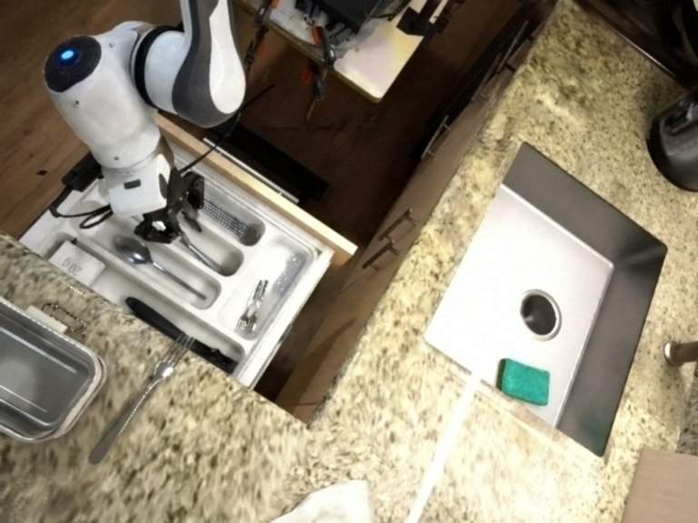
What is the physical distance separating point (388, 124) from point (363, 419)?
1440 mm

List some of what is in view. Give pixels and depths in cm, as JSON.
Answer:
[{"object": "teaspoon", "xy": [132, 252], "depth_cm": 82.8}, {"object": "sponge", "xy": [523, 388], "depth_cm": 99.6}, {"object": "wooden drawer", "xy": [324, 243], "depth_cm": 89.5}]

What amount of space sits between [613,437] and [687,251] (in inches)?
17.68

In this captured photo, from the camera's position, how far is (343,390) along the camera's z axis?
762mm

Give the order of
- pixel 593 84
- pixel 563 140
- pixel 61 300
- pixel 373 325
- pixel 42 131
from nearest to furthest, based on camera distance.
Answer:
pixel 61 300, pixel 373 325, pixel 563 140, pixel 593 84, pixel 42 131

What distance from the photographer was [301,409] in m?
1.009

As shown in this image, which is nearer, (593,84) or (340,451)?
(340,451)

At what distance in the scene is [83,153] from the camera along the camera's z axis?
5.214 feet

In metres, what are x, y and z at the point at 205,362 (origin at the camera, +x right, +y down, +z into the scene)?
(-0.206, 0.146, 0.721)

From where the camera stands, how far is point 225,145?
1739 mm

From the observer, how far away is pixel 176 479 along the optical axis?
2.180 ft

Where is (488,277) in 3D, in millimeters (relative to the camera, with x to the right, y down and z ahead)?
(298, 34, 1068)

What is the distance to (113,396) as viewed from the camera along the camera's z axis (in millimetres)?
669

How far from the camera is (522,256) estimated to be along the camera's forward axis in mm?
1108

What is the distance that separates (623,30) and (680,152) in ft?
1.138

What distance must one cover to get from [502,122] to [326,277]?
875 mm

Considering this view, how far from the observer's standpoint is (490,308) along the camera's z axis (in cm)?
104.8

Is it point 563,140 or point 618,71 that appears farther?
point 618,71
